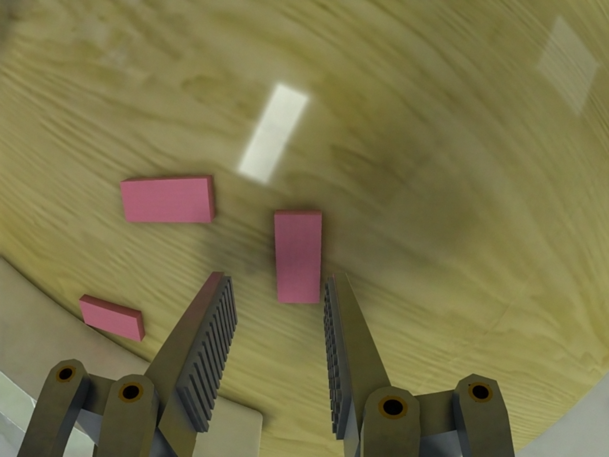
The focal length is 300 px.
The pink block at (299, 246) is at a depth of 13.1 cm.
The surface at (258, 420) and the pink block at (299, 246) are 14.0 cm apart.
Seen from the camera, the surface at (258, 420) lies at a depth of 18.1 cm.
A straight line from the surface at (539, 4) to the surface at (558, 194) would be 10.5 cm long.
The surface at (394, 199) is at a depth of 13.1 cm.
Relative to the camera, the surface at (539, 4) sits at a depth of 8.9 cm.
Of the pair the surface at (535, 426) and the surface at (84, 196), the one farther out is the surface at (535, 426).
